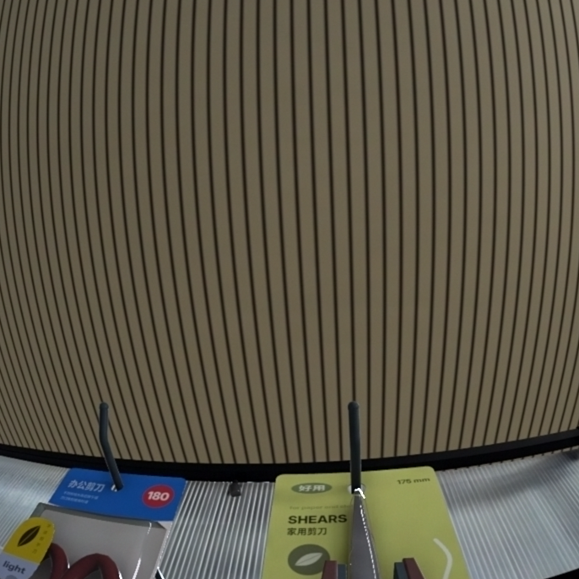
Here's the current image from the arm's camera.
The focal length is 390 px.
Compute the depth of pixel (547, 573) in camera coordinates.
Maybe 252 mm.

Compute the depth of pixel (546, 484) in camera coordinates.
Maybe 373 mm.

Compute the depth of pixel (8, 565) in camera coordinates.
Maybe 115 mm.

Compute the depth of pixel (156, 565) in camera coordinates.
Maybe 137 mm.

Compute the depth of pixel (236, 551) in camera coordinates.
Maybe 354 mm.

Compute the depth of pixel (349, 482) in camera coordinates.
Maybe 178 mm.

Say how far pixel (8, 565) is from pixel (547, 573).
My estimate is 439 mm.

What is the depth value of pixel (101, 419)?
I'd estimate 184 mm.

